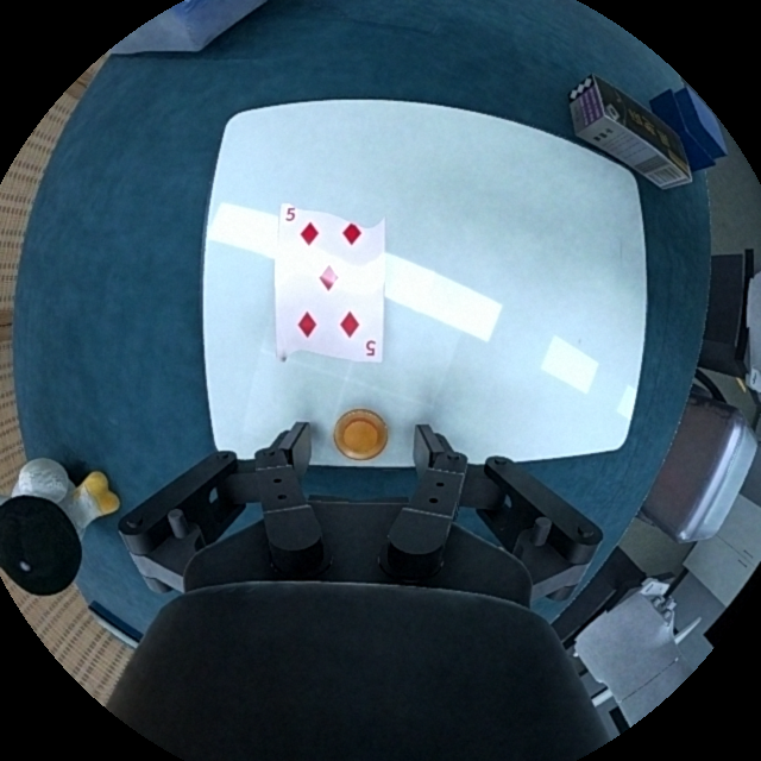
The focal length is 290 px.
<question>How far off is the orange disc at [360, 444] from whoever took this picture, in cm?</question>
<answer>around 15.6 cm</answer>
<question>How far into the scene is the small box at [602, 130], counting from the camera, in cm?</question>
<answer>around 10.8 cm</answer>
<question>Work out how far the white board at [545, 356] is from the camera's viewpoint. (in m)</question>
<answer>around 0.156 m</answer>
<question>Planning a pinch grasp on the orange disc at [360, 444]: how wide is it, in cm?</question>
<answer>around 2.8 cm</answer>
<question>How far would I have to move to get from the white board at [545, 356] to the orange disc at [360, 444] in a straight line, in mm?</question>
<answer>around 119 mm</answer>
